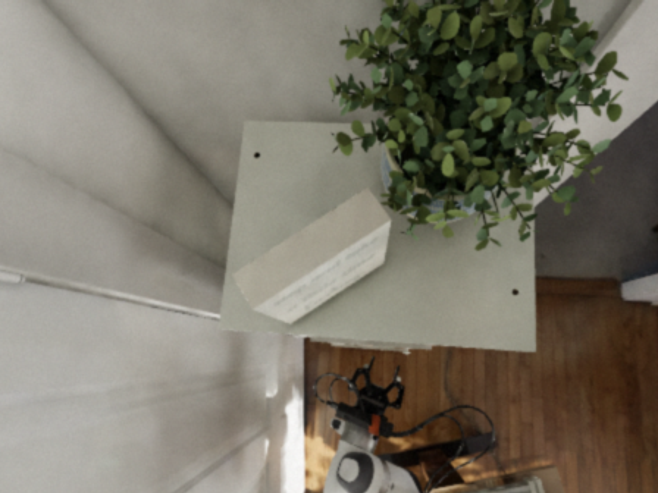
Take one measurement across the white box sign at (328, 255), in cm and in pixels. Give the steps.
Actual size ~ 14.6 cm
Edge pixels: (251, 305), (389, 217)
Size in pixels = sqrt((389 - 251)**2 + (305 - 217)**2) = 164 px
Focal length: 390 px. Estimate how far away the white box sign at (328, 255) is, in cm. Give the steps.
Distance from the camera = focal length * actual size / size in pixels = 390 * 14.6 / 164 = 34.7 cm
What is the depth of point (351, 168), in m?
0.547
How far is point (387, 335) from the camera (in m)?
0.502
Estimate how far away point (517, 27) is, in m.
0.290
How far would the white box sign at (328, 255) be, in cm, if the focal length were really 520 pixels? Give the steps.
Distance from the camera = focal length * actual size / size in pixels = 520 * 14.6 / 164 = 46.3 cm
